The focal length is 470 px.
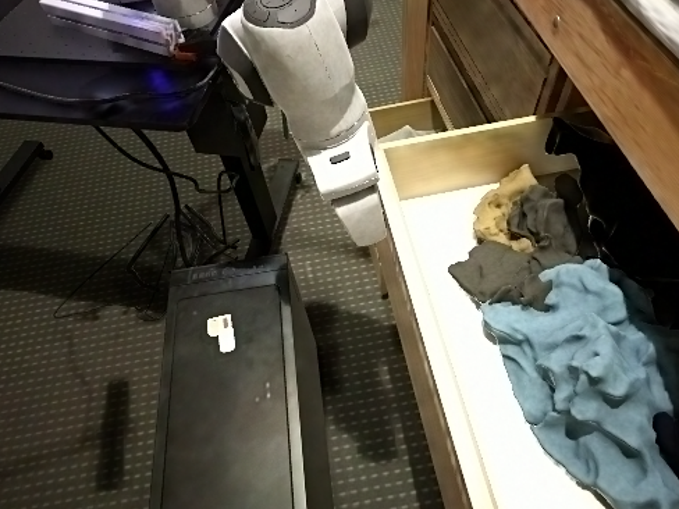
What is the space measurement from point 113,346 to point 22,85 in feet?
2.544

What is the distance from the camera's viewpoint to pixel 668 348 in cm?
54.8

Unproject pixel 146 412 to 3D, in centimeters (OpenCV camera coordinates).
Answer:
(-50.6, 41.5, 124.3)

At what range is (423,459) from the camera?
1.118 metres

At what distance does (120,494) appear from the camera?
1.137 m

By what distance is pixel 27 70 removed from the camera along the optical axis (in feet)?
2.827

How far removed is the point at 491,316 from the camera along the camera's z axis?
660 millimetres

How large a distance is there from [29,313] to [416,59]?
1.435 m

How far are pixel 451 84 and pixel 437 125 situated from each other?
361mm

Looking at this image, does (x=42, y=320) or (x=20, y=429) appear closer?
(x=20, y=429)

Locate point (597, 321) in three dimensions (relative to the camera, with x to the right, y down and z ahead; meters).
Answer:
(0.315, 0.082, 0.567)

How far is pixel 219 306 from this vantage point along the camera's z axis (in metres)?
0.869

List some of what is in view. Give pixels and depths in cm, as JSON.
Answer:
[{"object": "gray cloth", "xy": [557, 230], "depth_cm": 70.8}, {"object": "blue cloth", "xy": [573, 358], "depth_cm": 56.2}, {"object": "computer", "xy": [265, 355], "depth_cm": 80.8}, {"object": "khaki cloth", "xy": [494, 202], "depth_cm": 78.1}]

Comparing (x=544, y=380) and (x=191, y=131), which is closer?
(x=544, y=380)

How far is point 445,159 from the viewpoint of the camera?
772mm

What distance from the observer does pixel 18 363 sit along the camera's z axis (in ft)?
4.449

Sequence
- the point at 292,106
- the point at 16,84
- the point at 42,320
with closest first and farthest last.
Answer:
the point at 292,106 < the point at 16,84 < the point at 42,320

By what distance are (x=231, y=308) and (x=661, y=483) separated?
0.673m
